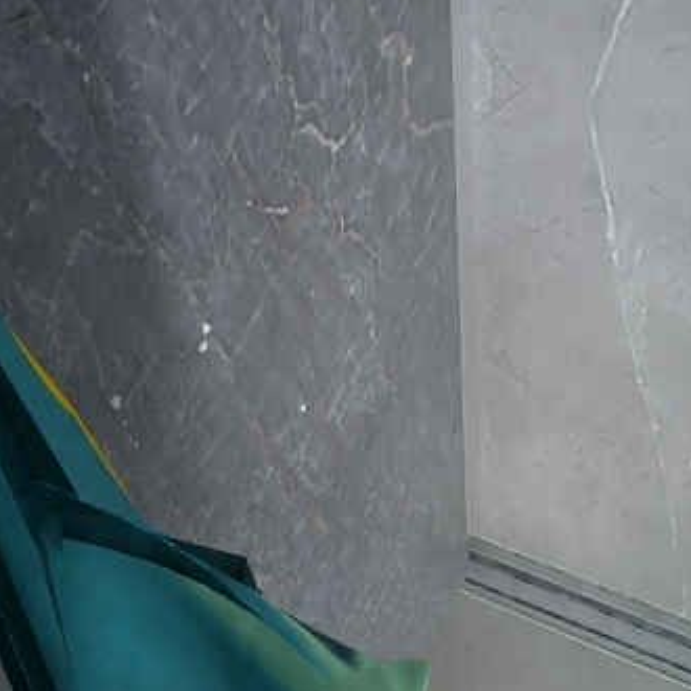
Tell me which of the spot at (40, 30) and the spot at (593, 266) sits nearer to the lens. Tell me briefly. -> The spot at (40, 30) is closer.
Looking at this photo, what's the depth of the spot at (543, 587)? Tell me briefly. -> Maybe 0.951 m.
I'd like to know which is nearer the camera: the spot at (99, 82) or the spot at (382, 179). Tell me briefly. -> Pretty sure it's the spot at (99, 82).
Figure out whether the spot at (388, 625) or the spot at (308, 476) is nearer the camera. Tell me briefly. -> That's the spot at (308, 476).
